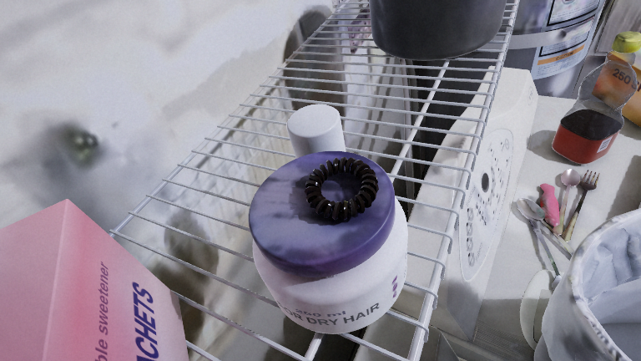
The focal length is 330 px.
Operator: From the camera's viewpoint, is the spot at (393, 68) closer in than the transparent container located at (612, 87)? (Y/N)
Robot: N
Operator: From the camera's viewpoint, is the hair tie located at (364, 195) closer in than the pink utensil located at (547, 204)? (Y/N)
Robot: Y
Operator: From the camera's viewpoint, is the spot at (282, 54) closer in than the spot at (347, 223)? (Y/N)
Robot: N
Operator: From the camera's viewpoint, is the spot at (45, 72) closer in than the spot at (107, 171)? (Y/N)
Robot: Y
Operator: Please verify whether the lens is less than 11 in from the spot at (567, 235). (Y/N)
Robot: N
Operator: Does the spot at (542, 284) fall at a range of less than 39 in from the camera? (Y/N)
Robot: Y
